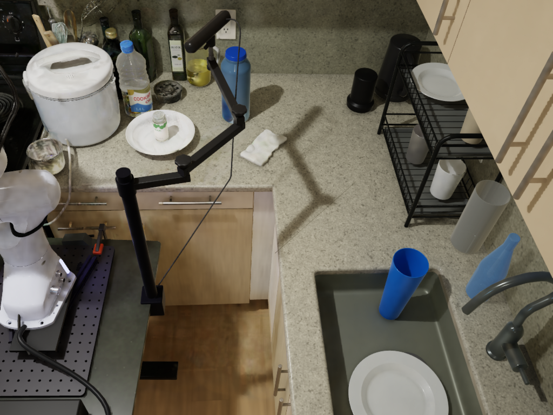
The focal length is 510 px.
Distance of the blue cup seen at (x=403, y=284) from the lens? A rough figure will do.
1.3 m
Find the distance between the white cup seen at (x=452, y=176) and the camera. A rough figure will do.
1.5 m
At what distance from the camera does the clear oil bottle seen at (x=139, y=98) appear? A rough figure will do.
1.8 m
